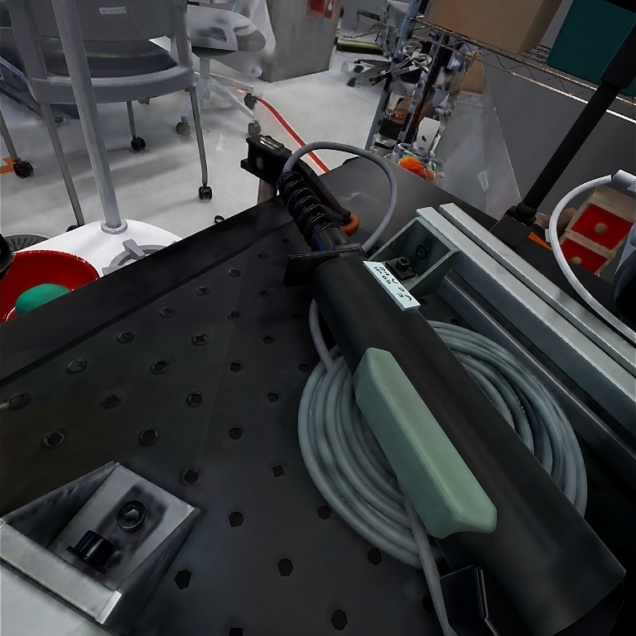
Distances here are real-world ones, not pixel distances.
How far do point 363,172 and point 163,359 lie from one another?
0.914 feet

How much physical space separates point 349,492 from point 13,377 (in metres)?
0.154

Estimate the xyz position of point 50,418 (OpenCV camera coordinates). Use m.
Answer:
(-0.112, 0.042, 0.163)

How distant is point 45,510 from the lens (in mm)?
116

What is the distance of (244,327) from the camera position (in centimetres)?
21.7

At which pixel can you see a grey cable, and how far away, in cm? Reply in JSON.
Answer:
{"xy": [322, 145], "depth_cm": 29.1}

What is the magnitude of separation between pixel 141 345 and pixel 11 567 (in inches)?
4.30

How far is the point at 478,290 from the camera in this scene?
24.6cm

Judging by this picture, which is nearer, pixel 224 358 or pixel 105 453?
pixel 105 453

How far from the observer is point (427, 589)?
150mm

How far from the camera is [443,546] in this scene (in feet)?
0.442

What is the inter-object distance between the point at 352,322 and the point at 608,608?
0.127 metres

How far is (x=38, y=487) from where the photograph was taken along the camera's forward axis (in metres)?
0.146

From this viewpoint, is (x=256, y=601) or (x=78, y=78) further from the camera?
(x=78, y=78)

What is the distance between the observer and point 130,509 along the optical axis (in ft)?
0.447

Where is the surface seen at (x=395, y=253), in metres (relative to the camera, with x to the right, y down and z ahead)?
(0.056, -0.046, 0.279)

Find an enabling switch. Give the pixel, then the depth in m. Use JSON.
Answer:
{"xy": [489, 509], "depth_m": 0.123}

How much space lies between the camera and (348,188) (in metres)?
0.356

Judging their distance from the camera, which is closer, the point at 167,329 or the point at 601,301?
the point at 167,329
